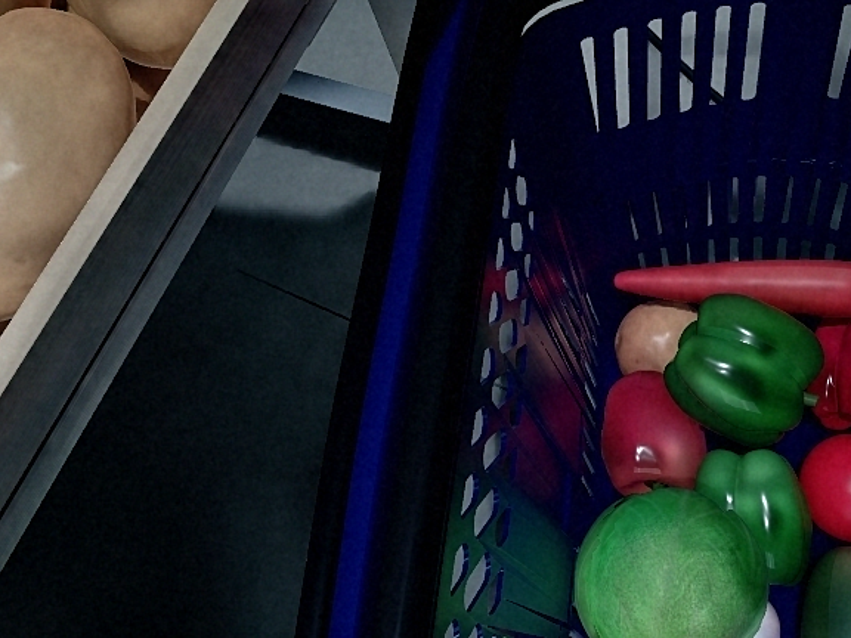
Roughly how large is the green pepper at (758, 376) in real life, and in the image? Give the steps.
Physical size ~ 9.3 cm
Edge pixels: (679, 337), (816, 405)
Size in pixels = sqrt((816 - 679)**2 + (405 - 337)**2) = 153 px
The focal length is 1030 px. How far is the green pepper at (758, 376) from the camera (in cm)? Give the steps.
Distance = focal length * physical size / size in pixels = 1030 * 9.3 / 153 = 62.6 cm
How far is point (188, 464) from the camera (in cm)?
76.1
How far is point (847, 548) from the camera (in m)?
0.611
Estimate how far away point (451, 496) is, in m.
0.387
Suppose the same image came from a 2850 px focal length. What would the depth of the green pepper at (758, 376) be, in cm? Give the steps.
Distance = focal length * physical size / size in pixels = 2850 * 9.3 / 153 = 173.2 cm
